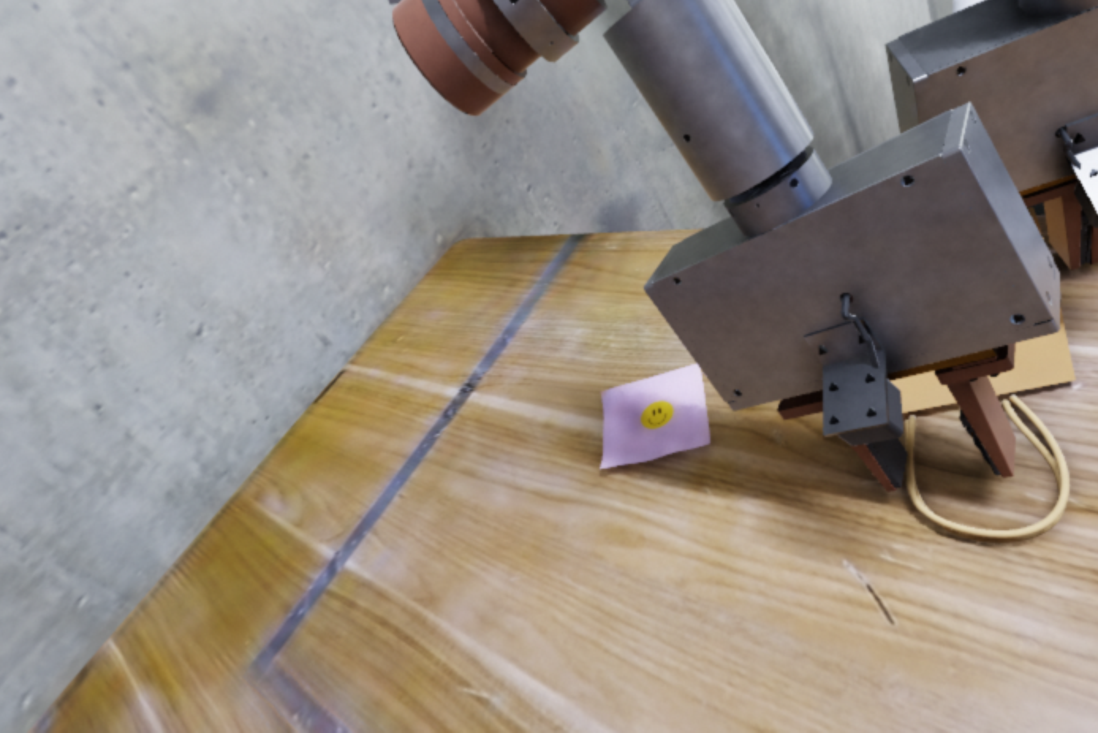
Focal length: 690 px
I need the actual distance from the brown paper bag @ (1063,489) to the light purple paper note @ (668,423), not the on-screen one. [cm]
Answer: It comes to 21.7 cm.
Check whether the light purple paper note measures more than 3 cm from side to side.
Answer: Yes.
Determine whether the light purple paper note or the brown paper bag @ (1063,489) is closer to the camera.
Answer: That would be the brown paper bag.
